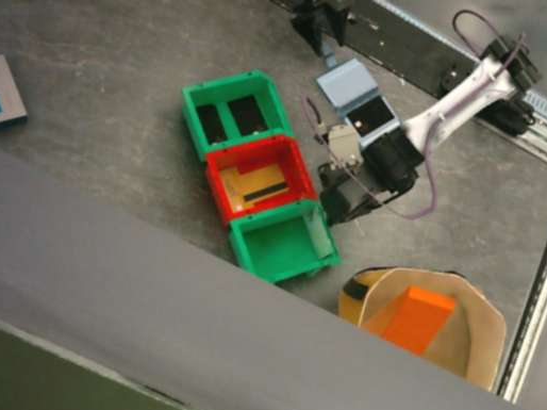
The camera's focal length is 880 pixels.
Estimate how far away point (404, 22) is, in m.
1.770
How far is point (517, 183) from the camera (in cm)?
178.0
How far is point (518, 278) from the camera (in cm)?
173.0
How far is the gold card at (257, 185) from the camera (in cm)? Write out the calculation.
Real span ≈ 8.5 cm
Edges: (240, 191), (284, 176)
Span in the image = √((284 - 240)² + (191 - 176)²) = 46 px
Distance = focal length · real span / span in the image = 880 · 8.5 / 46 = 162.6 cm
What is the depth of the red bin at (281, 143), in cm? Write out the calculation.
Real span ≈ 17.3 cm
Edges: (211, 190), (305, 165)
Span in the image = √((305 - 211)² + (190 - 165)²) = 97 px
Distance = focal length · real span / span in the image = 880 · 17.3 / 97 = 156.9 cm
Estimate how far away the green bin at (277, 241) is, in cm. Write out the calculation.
Real span ≈ 17.3 cm
Edges: (236, 258), (329, 231)
Span in the image = √((329 - 236)² + (258 - 231)²) = 97 px
Distance = focal length · real span / span in the image = 880 · 17.3 / 97 = 156.9 cm
